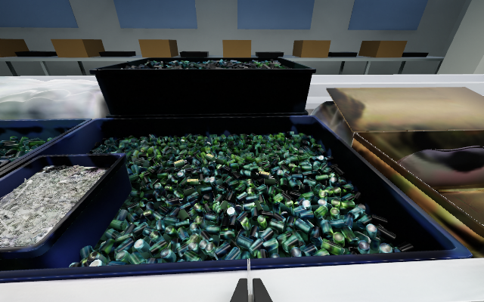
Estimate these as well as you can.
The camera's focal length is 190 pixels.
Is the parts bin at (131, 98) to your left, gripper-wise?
yes

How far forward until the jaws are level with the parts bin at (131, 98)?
27.4 cm more.

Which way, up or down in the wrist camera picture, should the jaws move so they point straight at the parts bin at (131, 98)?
The gripper should go up.

